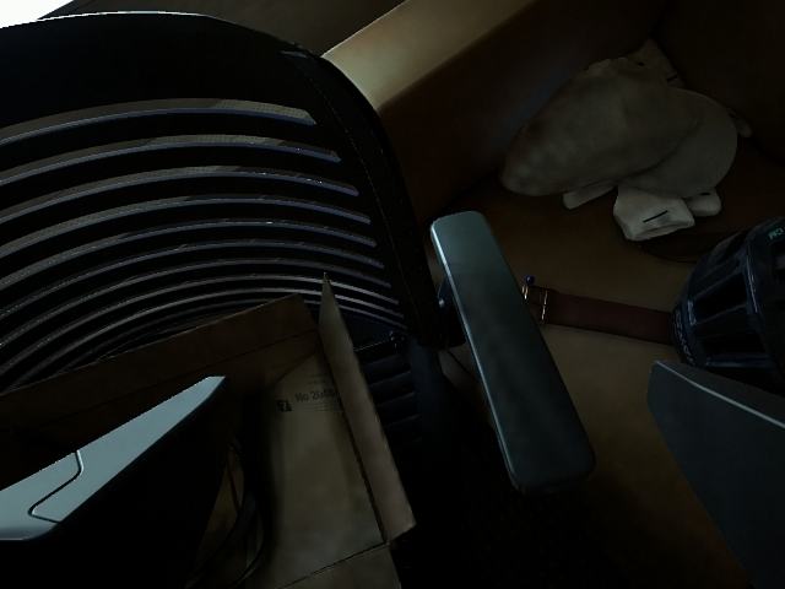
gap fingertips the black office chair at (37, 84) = 35.6 centimeters
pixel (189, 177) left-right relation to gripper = left
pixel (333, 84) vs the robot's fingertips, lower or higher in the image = higher
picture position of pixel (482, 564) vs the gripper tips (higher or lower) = lower
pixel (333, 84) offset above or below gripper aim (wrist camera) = up 6.3 centimeters
